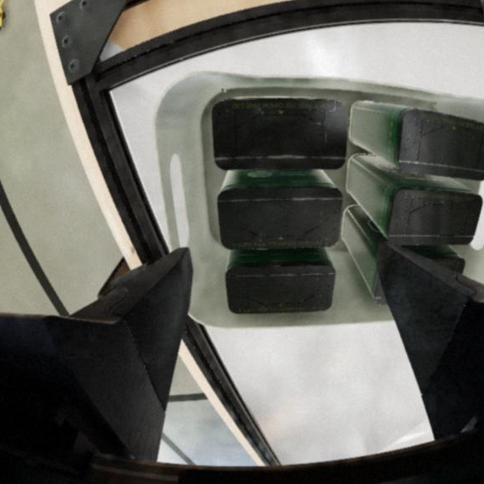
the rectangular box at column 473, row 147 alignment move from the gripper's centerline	9.7 cm to the right, 4.4 cm up
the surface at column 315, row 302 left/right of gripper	right
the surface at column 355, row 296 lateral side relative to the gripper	right
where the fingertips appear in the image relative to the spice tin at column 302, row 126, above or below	below
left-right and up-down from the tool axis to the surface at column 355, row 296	5.4 cm to the right, 6.3 cm down
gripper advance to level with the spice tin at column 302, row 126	3.3 cm
